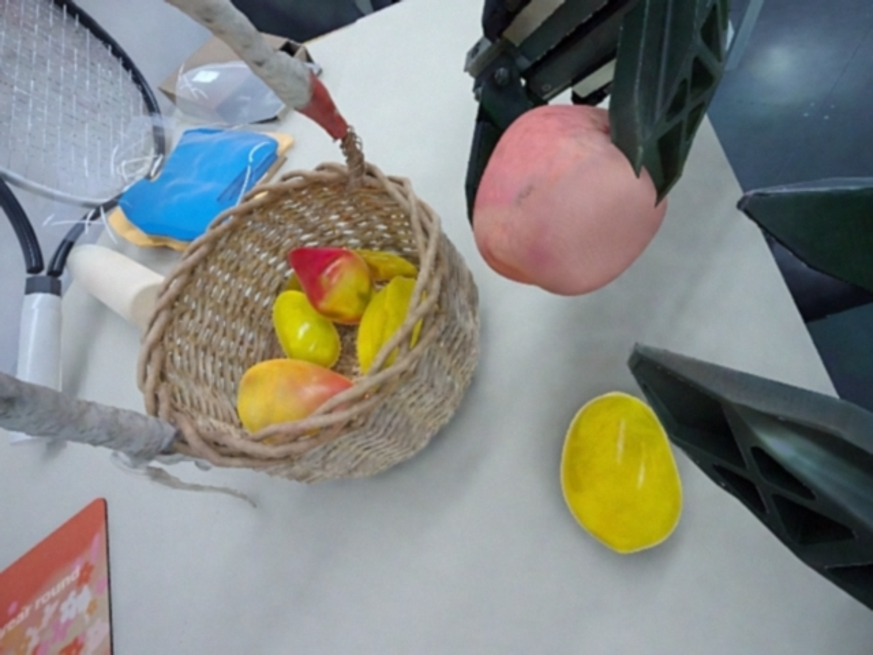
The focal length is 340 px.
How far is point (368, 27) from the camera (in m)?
0.56
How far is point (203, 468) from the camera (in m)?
0.19
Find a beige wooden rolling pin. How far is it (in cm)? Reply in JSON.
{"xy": [105, 268], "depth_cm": 37.8}
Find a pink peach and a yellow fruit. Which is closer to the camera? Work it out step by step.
Pink peach: pixel (546, 238), depth ≈ 9.0 cm
Yellow fruit: pixel (614, 464), depth ≈ 15.6 cm
Compare the depths: 9.0 < 15.6
Answer: pink peach
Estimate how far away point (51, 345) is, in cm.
37.2
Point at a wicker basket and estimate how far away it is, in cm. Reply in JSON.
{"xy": [355, 438], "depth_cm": 17.1}
